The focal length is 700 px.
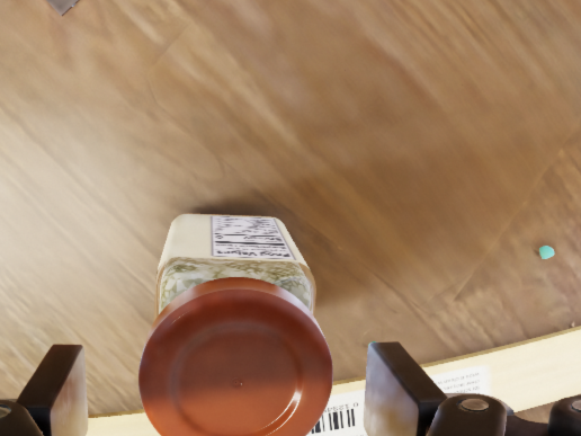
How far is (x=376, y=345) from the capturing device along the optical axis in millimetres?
152

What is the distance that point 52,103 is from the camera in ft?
0.789

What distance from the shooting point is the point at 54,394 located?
0.389ft

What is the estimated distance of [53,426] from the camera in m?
0.114

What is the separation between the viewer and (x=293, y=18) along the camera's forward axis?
9.67 inches

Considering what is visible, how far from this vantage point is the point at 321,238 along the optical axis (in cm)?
26.1

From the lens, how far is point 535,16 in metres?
0.257

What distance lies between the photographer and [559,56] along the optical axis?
10.26 inches

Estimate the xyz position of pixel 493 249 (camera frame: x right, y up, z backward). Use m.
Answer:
(0.081, -0.013, -0.271)

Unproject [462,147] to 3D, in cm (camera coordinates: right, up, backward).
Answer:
(6.6, 2.6, -26.2)

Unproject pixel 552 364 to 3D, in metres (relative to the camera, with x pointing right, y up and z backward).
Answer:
(0.111, -0.063, -0.280)

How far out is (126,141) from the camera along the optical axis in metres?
0.246
